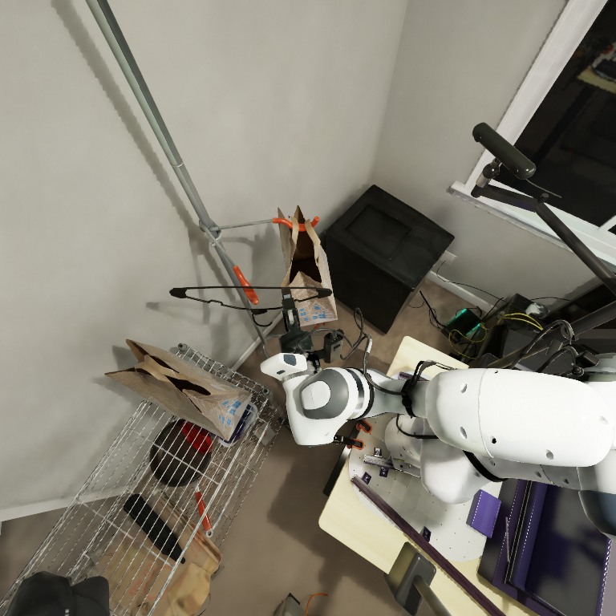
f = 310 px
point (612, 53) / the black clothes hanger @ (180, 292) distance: 1.55 metres
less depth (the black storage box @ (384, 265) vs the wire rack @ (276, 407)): The wire rack
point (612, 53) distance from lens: 1.01 metres
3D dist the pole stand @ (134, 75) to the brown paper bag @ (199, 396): 0.72 metres
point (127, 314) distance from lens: 1.04 metres
